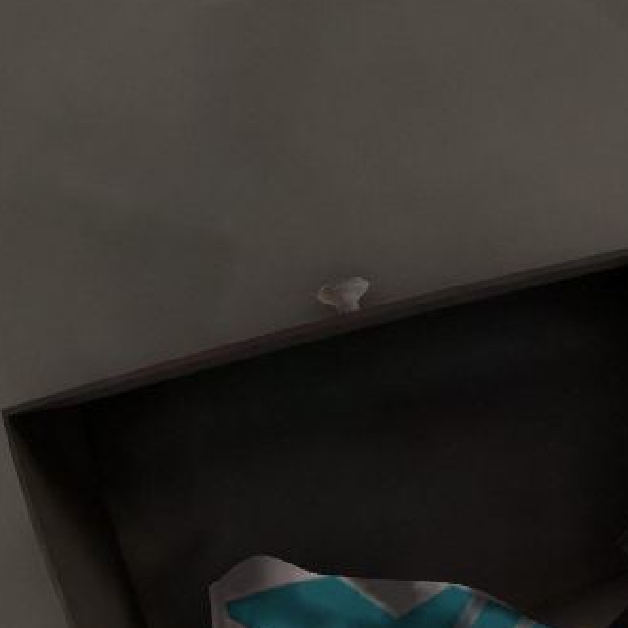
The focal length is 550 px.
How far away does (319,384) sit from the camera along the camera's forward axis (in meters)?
0.20

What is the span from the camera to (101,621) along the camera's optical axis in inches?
6.37

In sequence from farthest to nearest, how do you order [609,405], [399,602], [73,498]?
[609,405]
[73,498]
[399,602]

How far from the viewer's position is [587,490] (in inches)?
7.68

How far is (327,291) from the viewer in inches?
6.92

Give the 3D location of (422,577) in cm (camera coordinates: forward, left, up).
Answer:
(19.4, -4.3, -10.3)

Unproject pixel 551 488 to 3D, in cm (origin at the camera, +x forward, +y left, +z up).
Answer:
(19.6, -9.5, -6.8)

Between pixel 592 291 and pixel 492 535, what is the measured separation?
4.22 inches

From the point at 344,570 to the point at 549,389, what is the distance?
4.25 inches

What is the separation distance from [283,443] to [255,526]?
3.5 cm

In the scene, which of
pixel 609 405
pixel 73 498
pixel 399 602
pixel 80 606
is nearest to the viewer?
pixel 399 602

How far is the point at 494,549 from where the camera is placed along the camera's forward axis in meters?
0.19

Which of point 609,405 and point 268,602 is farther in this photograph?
point 609,405

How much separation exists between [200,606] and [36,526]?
3.23 inches

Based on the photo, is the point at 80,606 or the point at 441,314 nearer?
the point at 80,606

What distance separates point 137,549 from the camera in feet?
0.65

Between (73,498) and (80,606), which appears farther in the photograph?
(73,498)

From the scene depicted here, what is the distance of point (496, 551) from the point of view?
0.637 feet

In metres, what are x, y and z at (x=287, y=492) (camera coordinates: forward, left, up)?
(0.199, 0.010, -0.068)

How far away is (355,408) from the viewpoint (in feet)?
0.66

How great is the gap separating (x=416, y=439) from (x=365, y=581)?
10.1cm

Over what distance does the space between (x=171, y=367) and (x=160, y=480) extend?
73 mm

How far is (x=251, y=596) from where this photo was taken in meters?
0.10
